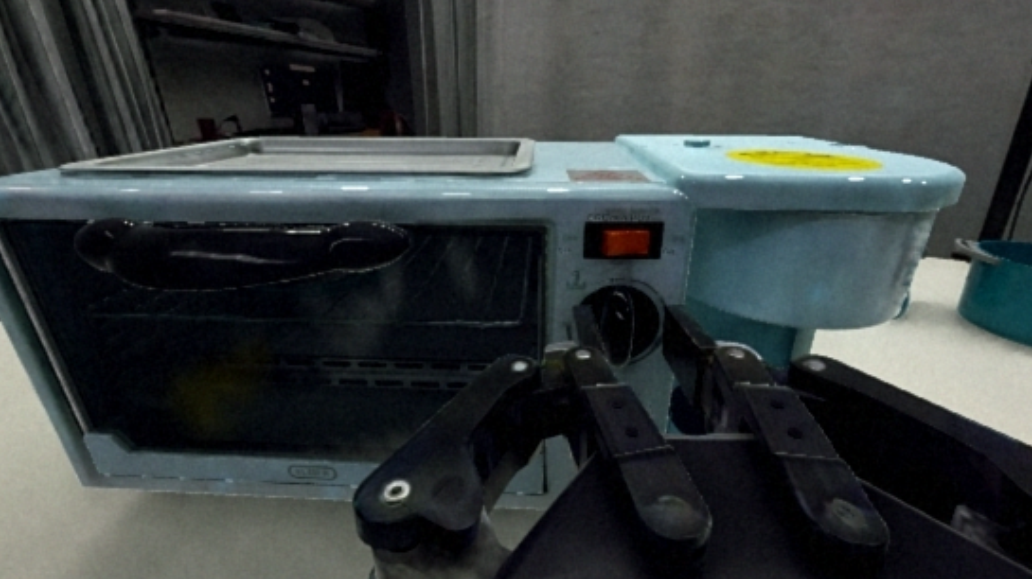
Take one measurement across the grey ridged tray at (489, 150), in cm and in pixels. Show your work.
Real size ~ 22.9 cm
Edges: (119, 157), (533, 157)
Size in the image = 533 - 119 = 414 px
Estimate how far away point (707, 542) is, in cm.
6.3
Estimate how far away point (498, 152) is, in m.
0.319
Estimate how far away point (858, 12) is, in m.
0.817
